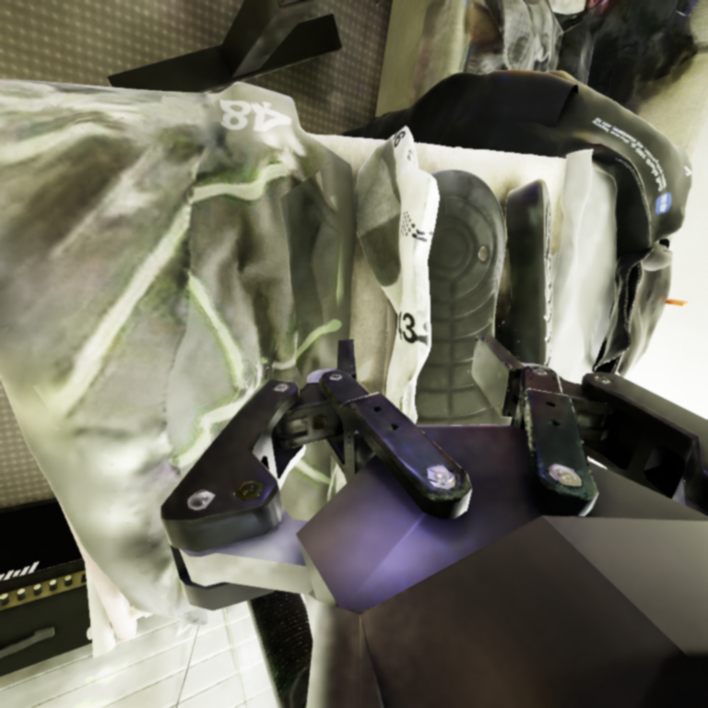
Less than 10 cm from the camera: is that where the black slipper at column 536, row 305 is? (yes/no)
No
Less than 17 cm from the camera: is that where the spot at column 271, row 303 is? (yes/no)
No
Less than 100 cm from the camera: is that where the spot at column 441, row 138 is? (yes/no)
Yes
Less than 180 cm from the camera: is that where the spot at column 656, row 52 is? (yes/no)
Yes
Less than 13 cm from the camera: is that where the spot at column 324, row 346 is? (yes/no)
No
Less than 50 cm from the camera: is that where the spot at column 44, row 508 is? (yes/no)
No
